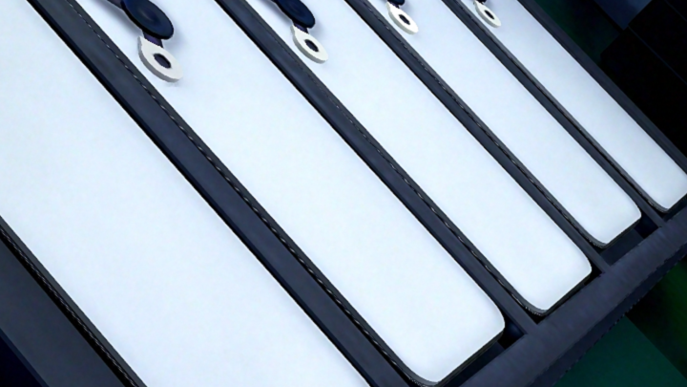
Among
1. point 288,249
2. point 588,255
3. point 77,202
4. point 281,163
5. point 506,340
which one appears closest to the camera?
point 77,202

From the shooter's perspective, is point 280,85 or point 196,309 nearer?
point 196,309

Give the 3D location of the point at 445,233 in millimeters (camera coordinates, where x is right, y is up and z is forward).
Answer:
(31, -12, 459)

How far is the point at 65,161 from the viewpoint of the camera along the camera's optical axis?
0.343 metres

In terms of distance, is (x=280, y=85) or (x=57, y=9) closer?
(x=57, y=9)

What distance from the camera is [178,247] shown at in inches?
13.76

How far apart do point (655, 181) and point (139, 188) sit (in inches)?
13.78

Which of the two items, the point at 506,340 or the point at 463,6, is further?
the point at 463,6

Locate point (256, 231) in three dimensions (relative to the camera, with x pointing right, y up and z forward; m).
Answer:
(-0.022, -0.010, 0.379)

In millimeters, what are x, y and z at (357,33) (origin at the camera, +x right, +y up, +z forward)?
(5, 56, 533)

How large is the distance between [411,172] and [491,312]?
2.31 inches

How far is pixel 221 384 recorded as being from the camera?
0.321m

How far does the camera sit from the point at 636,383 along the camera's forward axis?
0.630m

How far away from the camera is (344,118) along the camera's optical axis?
470 millimetres

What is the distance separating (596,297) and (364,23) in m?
0.130

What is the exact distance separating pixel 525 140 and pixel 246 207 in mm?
212

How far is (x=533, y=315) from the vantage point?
467 mm

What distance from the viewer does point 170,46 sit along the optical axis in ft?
1.388

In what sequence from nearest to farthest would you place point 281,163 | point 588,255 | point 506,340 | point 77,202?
point 77,202
point 281,163
point 506,340
point 588,255

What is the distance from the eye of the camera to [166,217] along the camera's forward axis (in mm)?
355

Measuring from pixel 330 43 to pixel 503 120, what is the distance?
9.4 cm

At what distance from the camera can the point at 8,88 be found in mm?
349

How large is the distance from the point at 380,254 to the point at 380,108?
90 mm
